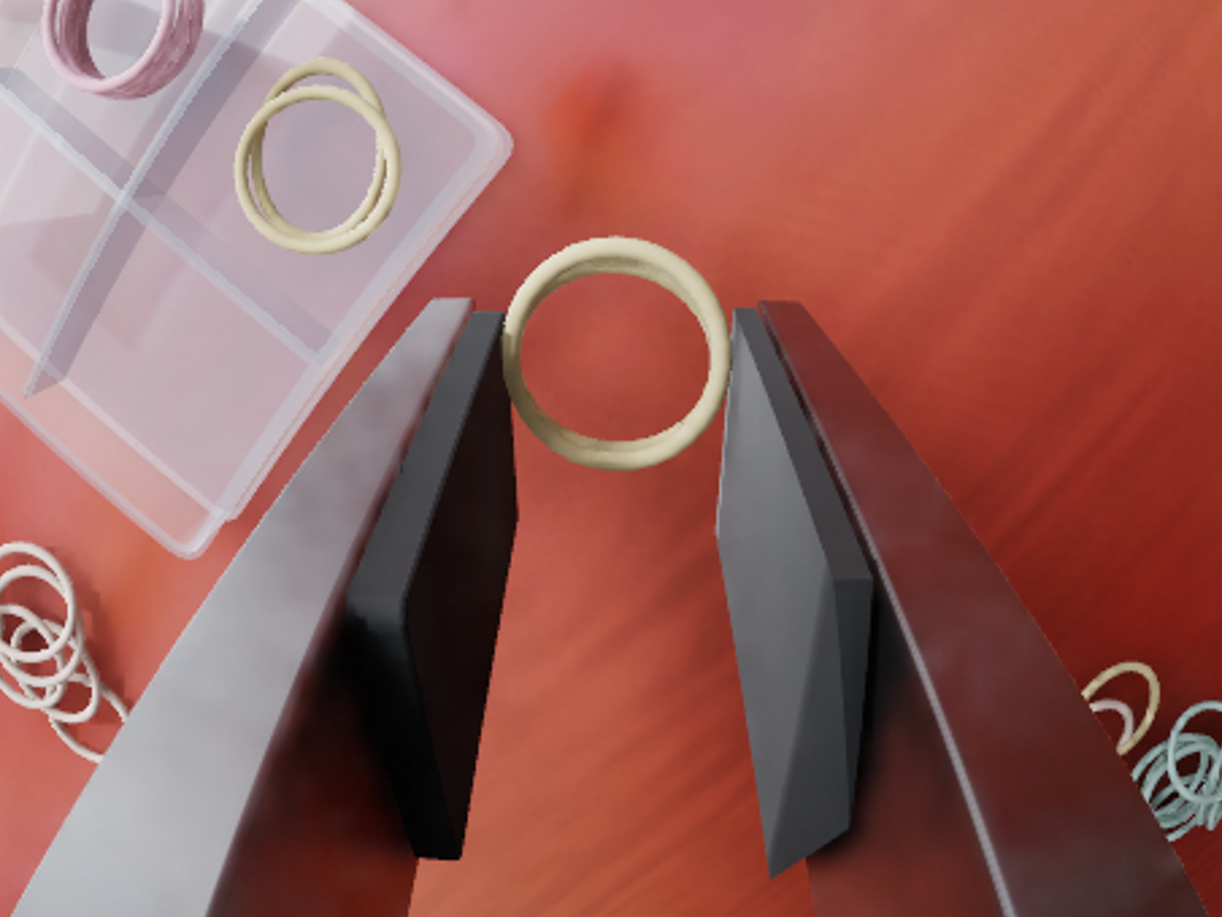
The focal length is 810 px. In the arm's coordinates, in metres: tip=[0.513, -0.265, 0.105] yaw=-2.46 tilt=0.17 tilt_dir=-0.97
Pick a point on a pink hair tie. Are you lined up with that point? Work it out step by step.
Pink hair tie: at (160, 33)
Spot straight below the gripper: (612, 361)
Error right in the picture ≈ -0.053 m
Error up in the picture ≈ 0.043 m
Picture right, in the arm's axes = (cos(yaw), sin(yaw)) = (cos(-2.46), sin(-2.46)) = (-0.777, -0.630)
Picture up, in the arm's axes = (-sin(yaw), cos(yaw)) = (0.630, -0.777)
Move = error right * picture right + error up * picture up = -0.053 * (-0.777, -0.630) + 0.043 * (0.630, -0.777) = (0.068, 0.000) m
New position = tip + move = (0.513, -0.265) + (0.068, 0.000) = (0.581, -0.265) m
Distance to move = sqrt(0.068^2 + 0.000^2) = 0.068 m
Lined up (within 0.02 m)? 0.068 >= 0.02, so no
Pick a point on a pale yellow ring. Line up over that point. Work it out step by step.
Pale yellow ring: at (396, 150)
Spot straight below the gripper: (612, 361)
Error right in the picture ≈ -0.025 m
Error up in the picture ≈ 0.027 m
Picture right, in the arm's axes = (cos(yaw), sin(yaw)) = (cos(-2.46), sin(-2.46)) = (-0.777, -0.630)
Picture up, in the arm's axes = (-sin(yaw), cos(yaw)) = (0.630, -0.777)
Move = error right * picture right + error up * picture up = -0.025 * (-0.777, -0.630) + 0.027 * (0.630, -0.777) = (0.036, -0.005) m
New position = tip + move = (0.513, -0.265) + (0.036, -0.005) = (0.549, -0.270) m
Distance to move = sqrt(0.036^2 + (-0.005)^2) = 0.036 m
Lined up before moving (within 0.02 m)? 0.036 >= 0.02, so no
